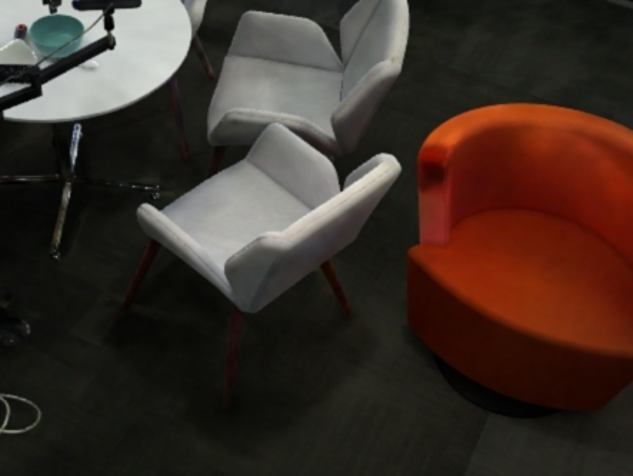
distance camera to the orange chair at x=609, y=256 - 3.17 metres
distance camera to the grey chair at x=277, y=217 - 3.11 metres
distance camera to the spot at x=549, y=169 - 3.20 metres
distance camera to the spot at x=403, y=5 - 3.29 metres
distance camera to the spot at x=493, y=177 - 3.20 metres
